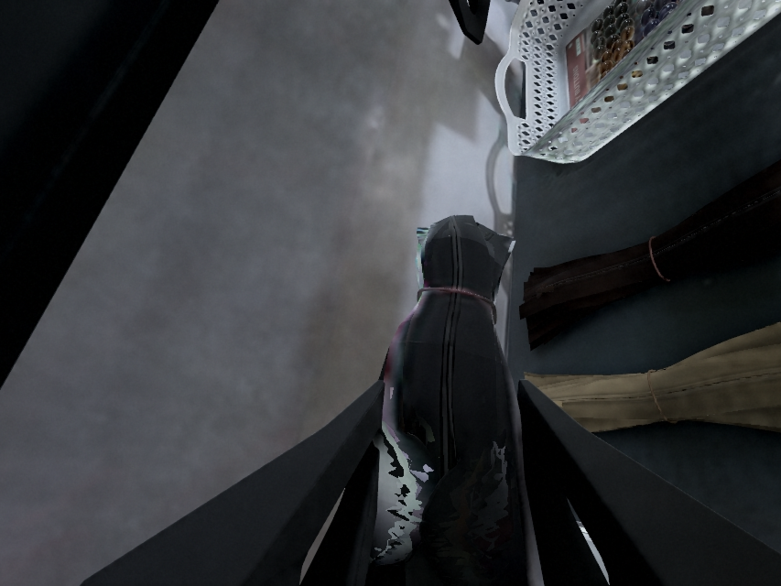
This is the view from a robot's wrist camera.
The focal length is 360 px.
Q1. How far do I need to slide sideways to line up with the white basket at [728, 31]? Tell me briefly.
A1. Something like 18.0 cm right.

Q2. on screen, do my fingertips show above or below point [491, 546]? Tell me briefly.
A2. The fingertips appear above point [491, 546] in the photo.

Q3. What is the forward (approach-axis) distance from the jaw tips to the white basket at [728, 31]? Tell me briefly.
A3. It's 20.3 cm.

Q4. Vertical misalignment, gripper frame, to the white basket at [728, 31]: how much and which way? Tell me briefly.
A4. Jog 13.1 cm up.

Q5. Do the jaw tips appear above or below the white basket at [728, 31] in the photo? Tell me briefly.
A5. In the photo, the jaw tips are below the white basket at [728, 31].

